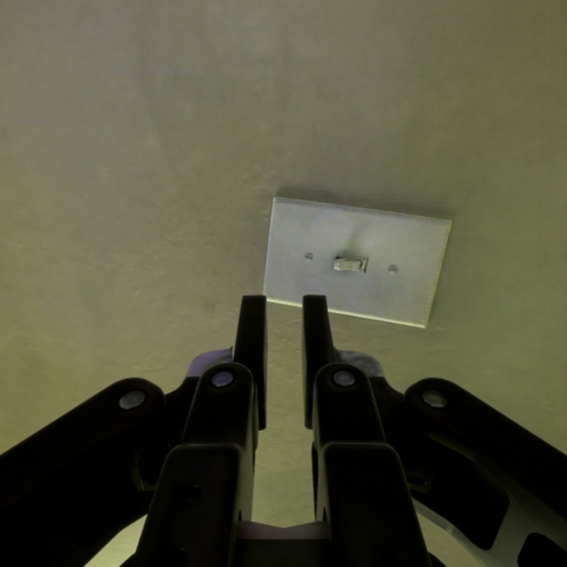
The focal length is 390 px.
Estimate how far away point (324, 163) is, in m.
0.272
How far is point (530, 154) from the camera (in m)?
0.248
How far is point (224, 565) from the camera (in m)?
0.048
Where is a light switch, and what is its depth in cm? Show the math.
Location: (390, 245)
Edge pixels: (267, 249), (439, 273)
Size in the image = √((439 - 267)² + (273 - 249)²) = 174 px
Real size ≈ 12.4 cm
Depth = focal length · real size / size in the image = 390 · 12.4 / 174 = 27.8 cm
